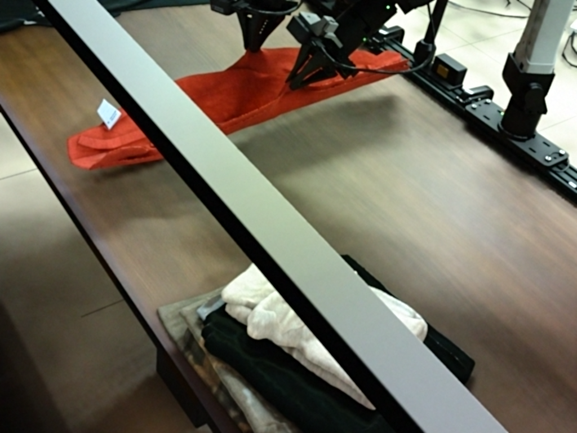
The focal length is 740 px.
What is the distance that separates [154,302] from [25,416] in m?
0.861

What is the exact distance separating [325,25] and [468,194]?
37.9cm

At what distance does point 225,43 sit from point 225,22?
87 mm

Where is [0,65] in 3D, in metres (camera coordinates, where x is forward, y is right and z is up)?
(1.335, -0.517, 0.270)

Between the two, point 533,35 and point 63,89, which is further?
point 63,89

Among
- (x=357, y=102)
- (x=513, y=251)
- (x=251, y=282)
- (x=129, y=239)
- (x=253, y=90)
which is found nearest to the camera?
(x=251, y=282)

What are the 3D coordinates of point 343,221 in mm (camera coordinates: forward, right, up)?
(1147, 85, -8)

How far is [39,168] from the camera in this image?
118.2 centimetres

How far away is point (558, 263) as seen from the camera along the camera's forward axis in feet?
3.752

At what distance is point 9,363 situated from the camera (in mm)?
1752

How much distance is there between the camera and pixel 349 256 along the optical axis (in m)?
1.044

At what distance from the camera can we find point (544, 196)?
1265mm

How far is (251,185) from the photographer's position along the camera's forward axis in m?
0.581

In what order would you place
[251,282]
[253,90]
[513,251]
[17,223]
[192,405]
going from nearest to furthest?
1. [251,282]
2. [513,251]
3. [253,90]
4. [192,405]
5. [17,223]

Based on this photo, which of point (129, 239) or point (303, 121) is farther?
point (303, 121)

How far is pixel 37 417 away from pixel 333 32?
109.2cm

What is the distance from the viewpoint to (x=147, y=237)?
41.89 inches

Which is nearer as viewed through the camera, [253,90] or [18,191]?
[253,90]

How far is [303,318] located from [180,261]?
0.551 metres

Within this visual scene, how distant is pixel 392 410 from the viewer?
454 mm

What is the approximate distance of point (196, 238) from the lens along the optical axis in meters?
1.077

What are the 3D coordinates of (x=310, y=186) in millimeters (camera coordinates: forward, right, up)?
(1199, 36, 48)

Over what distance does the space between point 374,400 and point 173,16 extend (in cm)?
124.7
